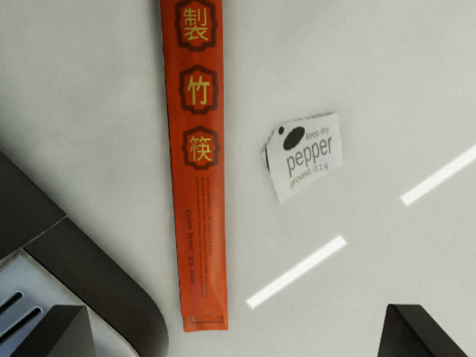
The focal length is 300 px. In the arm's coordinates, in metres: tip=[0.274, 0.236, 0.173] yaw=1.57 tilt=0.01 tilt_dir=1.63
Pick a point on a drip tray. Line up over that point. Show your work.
Drip tray: at (56, 257)
Going straight down, the gripper lands at: (236, 208)
Offset right in the image ≈ -0.084 m
Offset up in the image ≈ -0.014 m
Image right, in the arm's axes = (cos(yaw), sin(yaw)) = (cos(1.57), sin(1.57)) = (0.001, 1.000)
Image up, in the arm's axes = (-sin(yaw), cos(yaw)) = (-1.000, 0.001)
Move = offset right * image right + offset up * image up = -0.084 * (0.001, 1.000) + (-0.014) * (-1.000, 0.001) = (0.014, -0.084) m
Target = tip + move = (0.274, 0.236) + (0.014, -0.084) = (0.288, 0.152) m
Distance to move = sqrt(0.014^2 + (-0.084)^2) = 0.085 m
Lined up before the move (within 0.02 m)? 0.085 >= 0.02, so no
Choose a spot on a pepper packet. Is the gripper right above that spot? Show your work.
Pepper packet: at (317, 150)
Going straight down, the gripper lands at: (236, 208)
Offset right in the image ≈ 0.042 m
Offset up in the image ≈ 0.032 m
Image right, in the arm's axes = (cos(yaw), sin(yaw)) = (cos(1.57), sin(1.57)) = (0.001, 1.000)
Image up, in the arm's axes = (-sin(yaw), cos(yaw)) = (-1.000, 0.001)
Move = offset right * image right + offset up * image up = 0.042 * (0.001, 1.000) + 0.032 * (-1.000, 0.001) = (-0.032, 0.042) m
Target = tip + move = (0.274, 0.236) + (-0.032, 0.042) = (0.242, 0.278) m
Distance to move = sqrt((-0.032)^2 + 0.042^2) = 0.053 m
Lined up (within 0.02 m)? 0.053 >= 0.02, so no
